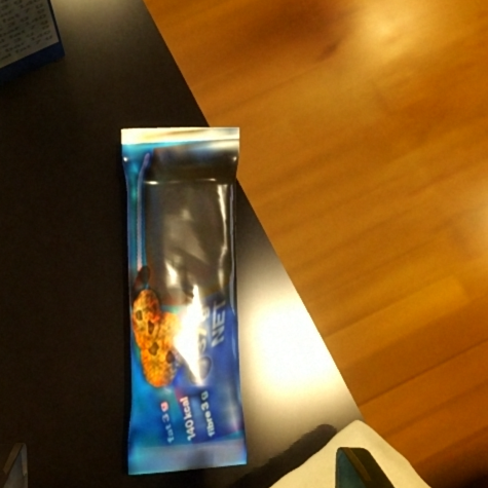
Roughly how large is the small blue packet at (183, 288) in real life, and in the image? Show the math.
Real span ≈ 13.7 cm
Edges: (180, 127), (187, 469)
Span in pixels = √((187 - 180)² + (469 - 127)²) = 342 px
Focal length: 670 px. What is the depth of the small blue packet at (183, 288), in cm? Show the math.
Distance = focal length × real span / span in pixels = 670 × 13.7 / 342 = 26.8 cm
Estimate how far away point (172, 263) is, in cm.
26.3
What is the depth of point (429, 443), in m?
1.000
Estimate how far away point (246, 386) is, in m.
0.274
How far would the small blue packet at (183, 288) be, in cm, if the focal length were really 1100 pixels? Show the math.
Distance = focal length × real span / span in pixels = 1100 × 13.7 / 342 = 44.1 cm
